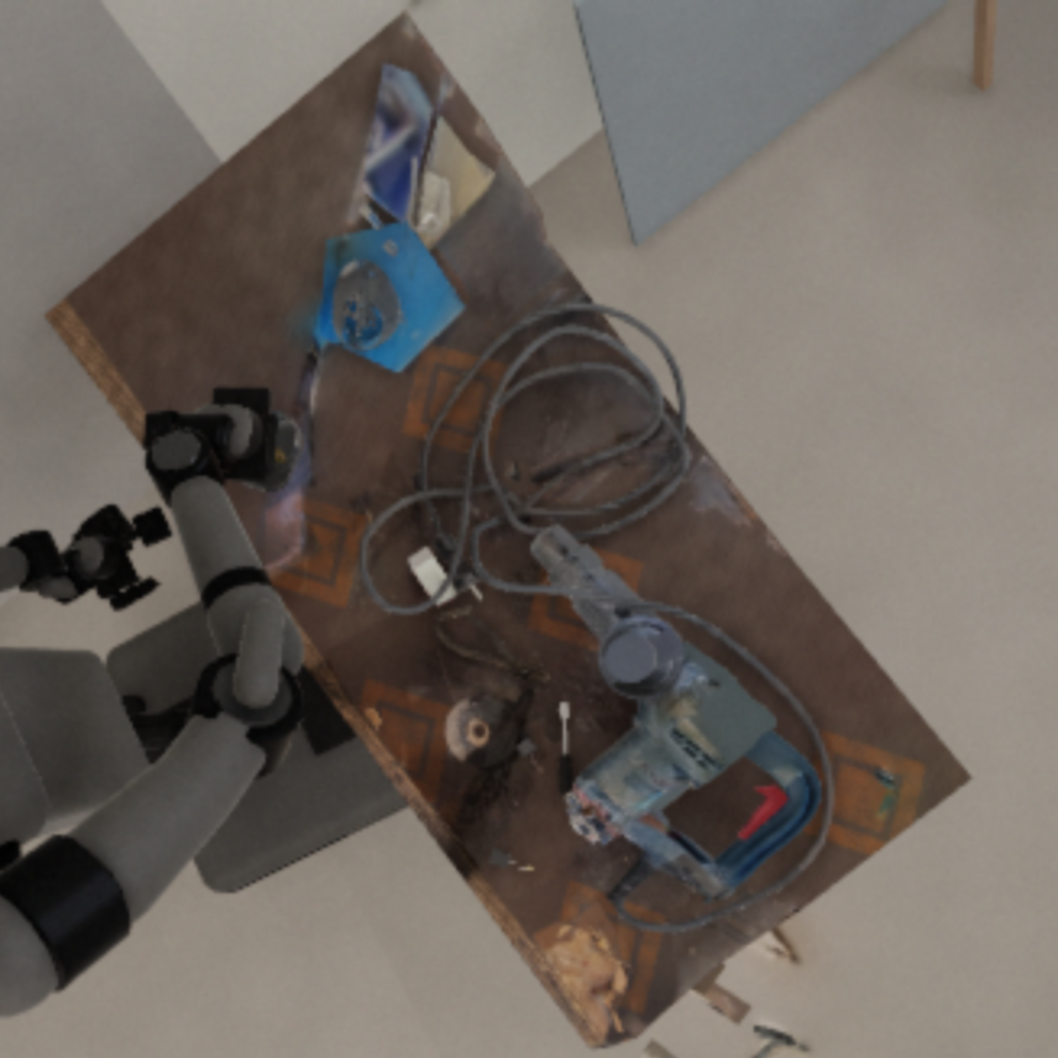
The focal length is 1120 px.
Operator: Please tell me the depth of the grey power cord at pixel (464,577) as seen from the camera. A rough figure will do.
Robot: Maybe 1.3 m.
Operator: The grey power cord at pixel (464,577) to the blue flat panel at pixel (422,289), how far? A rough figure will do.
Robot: About 0.4 m, straight-line.
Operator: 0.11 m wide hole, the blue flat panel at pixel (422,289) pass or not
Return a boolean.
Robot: False
